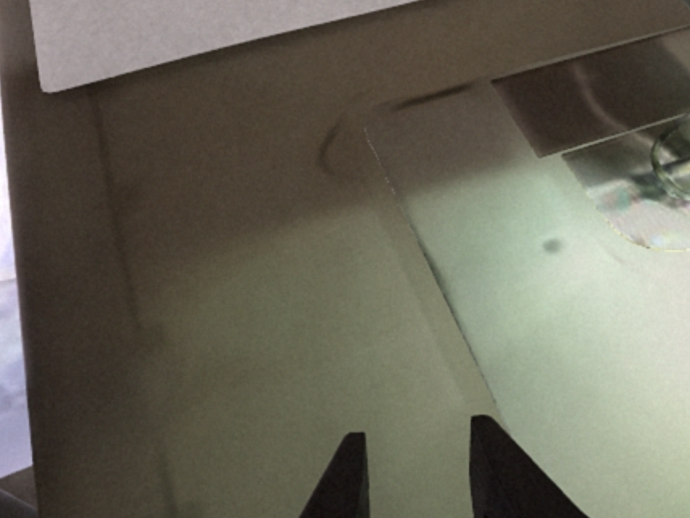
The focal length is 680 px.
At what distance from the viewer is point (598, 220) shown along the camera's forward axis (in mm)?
198

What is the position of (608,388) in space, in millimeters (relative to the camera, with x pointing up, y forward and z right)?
(-33, 170, 67)

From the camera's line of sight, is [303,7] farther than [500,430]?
Yes

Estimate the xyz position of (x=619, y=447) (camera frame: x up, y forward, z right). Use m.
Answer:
(-0.045, 0.162, 0.066)

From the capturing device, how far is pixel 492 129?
0.220m

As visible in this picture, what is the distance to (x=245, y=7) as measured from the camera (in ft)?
0.819

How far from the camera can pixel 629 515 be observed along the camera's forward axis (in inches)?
6.04

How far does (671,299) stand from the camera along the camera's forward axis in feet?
0.599

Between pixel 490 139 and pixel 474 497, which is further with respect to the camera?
pixel 490 139

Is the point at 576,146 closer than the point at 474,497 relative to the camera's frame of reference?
No

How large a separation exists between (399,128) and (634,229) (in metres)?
0.080

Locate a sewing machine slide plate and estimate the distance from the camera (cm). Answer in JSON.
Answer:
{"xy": [637, 97], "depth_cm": 22.3}

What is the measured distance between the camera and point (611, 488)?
0.515 feet

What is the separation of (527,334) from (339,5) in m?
0.143

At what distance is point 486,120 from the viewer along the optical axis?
222mm

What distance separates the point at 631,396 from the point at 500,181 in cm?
7.4

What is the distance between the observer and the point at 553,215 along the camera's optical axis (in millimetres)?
200
